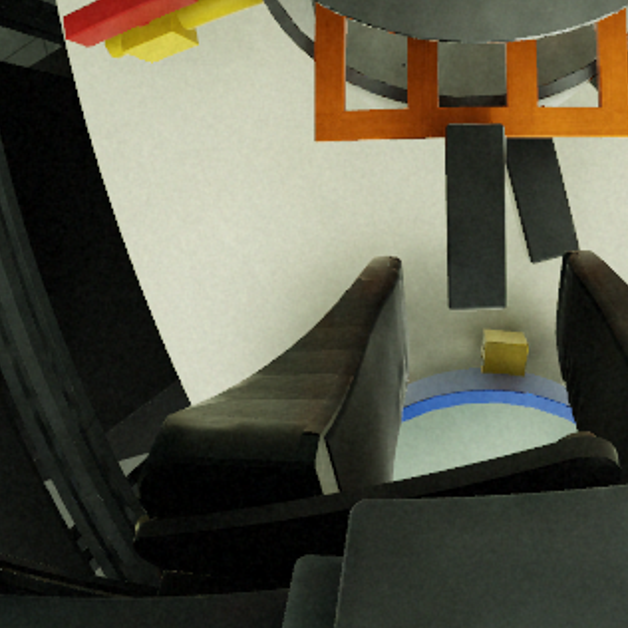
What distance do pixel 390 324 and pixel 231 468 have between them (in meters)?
0.054

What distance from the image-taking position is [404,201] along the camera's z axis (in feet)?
0.772

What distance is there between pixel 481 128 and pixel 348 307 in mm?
60

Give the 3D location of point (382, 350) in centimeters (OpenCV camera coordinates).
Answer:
(1.1, 0.6, 10.3)

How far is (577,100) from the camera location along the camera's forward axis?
0.211 meters

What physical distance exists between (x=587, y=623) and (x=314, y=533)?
0.032 m

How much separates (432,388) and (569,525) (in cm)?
19.0

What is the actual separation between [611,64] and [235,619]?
0.151m

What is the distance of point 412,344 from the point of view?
0.810ft

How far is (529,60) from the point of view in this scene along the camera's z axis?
141 mm

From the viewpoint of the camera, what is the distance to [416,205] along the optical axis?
0.770 feet

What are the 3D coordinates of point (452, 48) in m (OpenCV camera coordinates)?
(0.050, -0.101, 0.215)

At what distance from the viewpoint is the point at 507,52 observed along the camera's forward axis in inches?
5.61

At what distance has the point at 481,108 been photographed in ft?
0.483

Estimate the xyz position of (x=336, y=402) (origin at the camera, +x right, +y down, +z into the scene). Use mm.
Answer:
(3, 10, 72)

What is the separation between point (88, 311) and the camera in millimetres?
615

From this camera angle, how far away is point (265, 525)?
5.6 cm
